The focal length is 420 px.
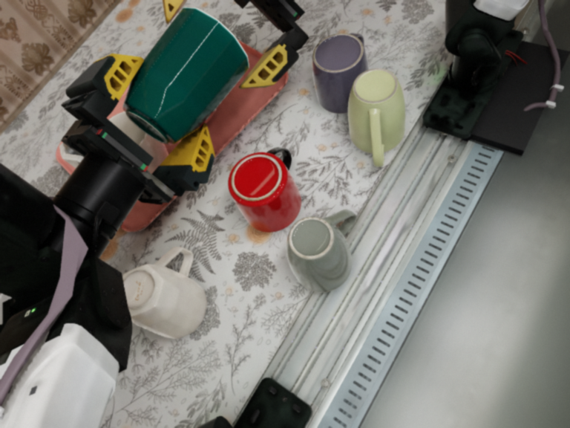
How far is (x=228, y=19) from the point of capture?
0.810 meters

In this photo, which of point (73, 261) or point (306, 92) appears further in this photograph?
point (306, 92)

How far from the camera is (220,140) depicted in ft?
2.273

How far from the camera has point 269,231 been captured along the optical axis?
0.604 metres

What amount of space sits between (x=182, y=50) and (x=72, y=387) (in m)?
0.282

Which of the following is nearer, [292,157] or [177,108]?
[177,108]

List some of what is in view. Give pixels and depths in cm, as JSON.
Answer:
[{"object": "white mug", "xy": [159, 305], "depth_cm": 48.8}, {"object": "red mug", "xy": [275, 189], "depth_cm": 53.6}, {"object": "gray mug", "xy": [311, 244], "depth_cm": 48.1}, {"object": "light green mug", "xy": [387, 131], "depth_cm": 57.3}, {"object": "dark green mug", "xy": [188, 79], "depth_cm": 37.6}]

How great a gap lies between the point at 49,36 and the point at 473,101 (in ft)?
2.700

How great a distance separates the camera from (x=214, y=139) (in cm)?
69.7

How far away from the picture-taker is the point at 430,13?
2.318ft

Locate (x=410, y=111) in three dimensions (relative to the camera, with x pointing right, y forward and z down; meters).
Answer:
(0.191, 0.639, -0.157)

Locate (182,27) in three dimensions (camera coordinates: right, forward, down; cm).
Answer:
(-9.3, 38.1, -17.0)

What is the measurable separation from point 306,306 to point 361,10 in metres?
0.529

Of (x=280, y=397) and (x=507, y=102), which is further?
(x=507, y=102)

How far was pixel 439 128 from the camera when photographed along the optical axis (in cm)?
59.5

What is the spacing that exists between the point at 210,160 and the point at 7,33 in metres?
0.653

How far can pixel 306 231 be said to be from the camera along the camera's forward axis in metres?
0.489

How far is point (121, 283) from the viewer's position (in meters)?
0.332
